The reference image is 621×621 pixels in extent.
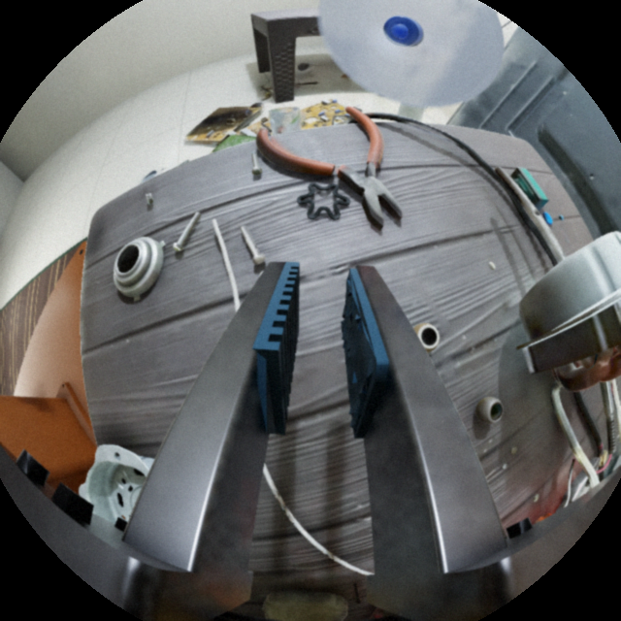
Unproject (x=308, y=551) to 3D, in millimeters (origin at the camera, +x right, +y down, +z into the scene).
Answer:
(-1, 136, 89)

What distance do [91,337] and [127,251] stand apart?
66 millimetres

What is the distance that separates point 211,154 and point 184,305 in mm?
128

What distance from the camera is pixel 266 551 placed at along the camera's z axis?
8.8cm

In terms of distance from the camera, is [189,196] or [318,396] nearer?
[318,396]

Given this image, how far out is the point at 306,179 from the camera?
147 millimetres

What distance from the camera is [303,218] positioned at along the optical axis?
5.46 inches

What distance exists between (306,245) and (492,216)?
149mm

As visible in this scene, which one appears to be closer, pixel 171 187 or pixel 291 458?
pixel 291 458

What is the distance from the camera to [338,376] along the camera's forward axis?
11.6 centimetres

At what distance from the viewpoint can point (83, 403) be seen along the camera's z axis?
246 mm

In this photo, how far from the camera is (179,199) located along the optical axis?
0.479ft

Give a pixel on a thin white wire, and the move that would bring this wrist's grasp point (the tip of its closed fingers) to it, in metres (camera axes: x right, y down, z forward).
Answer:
[327, 553], offset (0.006, 0.136, 0.009)

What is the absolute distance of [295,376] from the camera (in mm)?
116

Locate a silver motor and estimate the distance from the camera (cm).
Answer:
(566, 305), 6.5 cm

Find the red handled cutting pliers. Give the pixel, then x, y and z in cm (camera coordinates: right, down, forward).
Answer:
(363, 185), at (3.3, -7.8, 13.6)

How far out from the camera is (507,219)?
14.3 cm

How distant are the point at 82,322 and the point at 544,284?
282 millimetres

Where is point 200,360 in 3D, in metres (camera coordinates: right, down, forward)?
(-0.058, 0.026, 0.118)

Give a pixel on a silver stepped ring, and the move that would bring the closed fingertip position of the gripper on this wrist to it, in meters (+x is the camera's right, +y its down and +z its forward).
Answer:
[132,288], offset (-0.112, -0.010, 0.045)
